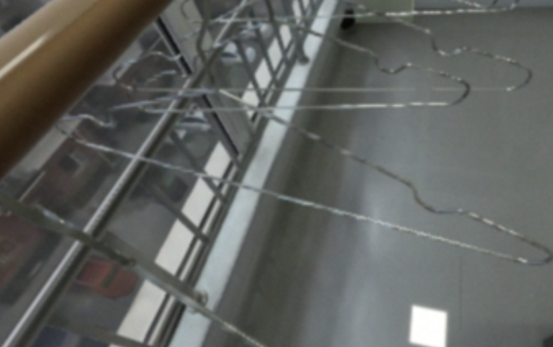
[request] Give the depth of the surface at <123, 246> relative to the camera. In inches, please.
[reply] approx. 32.2 inches
[request] What distance is the surface at <241, 51> from the camera at? In inches, please.
[reply] approx. 43.6 inches
[request] Depth of the metal balcony railing at pixel <28, 328> from the viewer? In inches, please.
[reply] approx. 26.5 inches
[request] For this image, determine the depth of the surface at <241, 164>. In inches, please.
[reply] approx. 49.0 inches
[request] depth of the surface at <102, 18>
In inches, please.
[reply] approx. 4.7 inches
